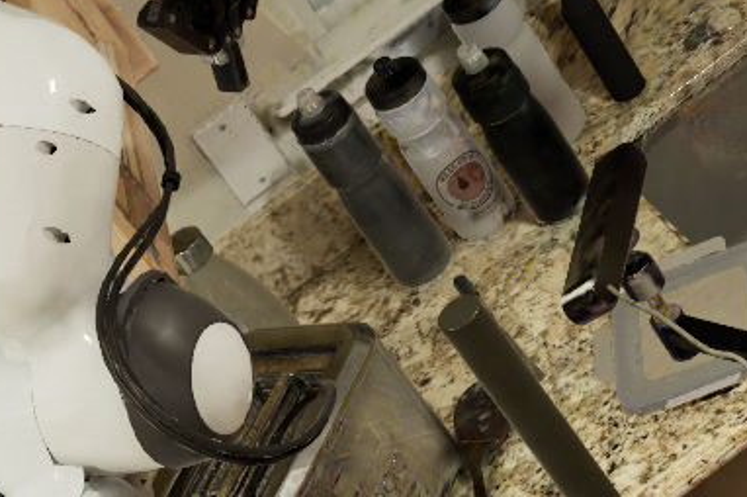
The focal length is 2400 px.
Edge to edge, the grey bottle @ (x=351, y=161) spans 0.07 m.
Side to side, the width of the clear bottle @ (x=435, y=134) is about 0.07 m.
